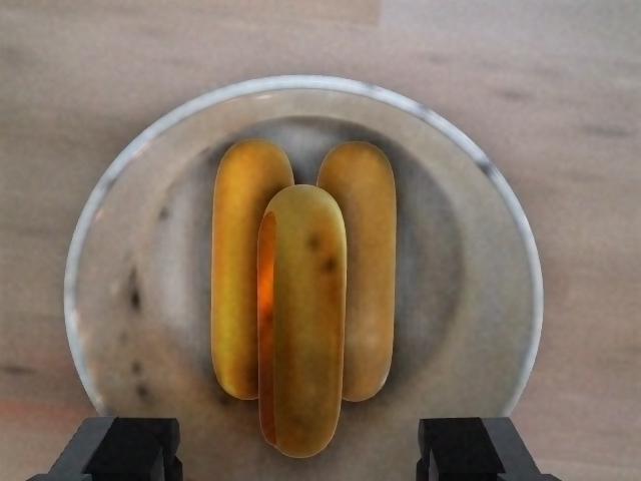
Between point (208, 307) and point (533, 288), the one closer to the camera is point (533, 288).
The depth of point (430, 411) is 7in.
The segment joining point (401, 373) and point (252, 155) has a length of 3in.
The Euclidean distance from point (97, 429) to point (430, 411) measures 4in.
